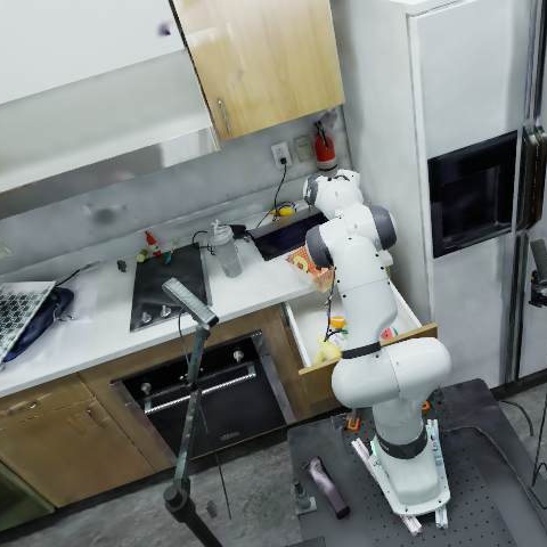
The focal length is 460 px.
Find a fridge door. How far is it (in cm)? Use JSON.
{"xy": [482, 62], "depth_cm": 118.1}
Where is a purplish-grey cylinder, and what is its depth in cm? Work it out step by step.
Pixel: (329, 494)
Endpoints: (309, 461), (348, 514)
Size in the image = sqrt((348 - 309)^2 + (514 - 461)^2) = 66 px
Actual size: about 16.1 cm
Distance from the camera = focal length * actual size / size in the image = 460 * 16.1 / 66 = 112.2 cm
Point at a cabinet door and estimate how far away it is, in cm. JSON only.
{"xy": [79, 440], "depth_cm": 184.4}
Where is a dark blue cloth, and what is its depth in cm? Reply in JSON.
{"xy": [58, 295], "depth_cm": 182.8}
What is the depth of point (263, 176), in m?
2.050
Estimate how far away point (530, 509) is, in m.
1.064
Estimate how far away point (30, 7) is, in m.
1.233
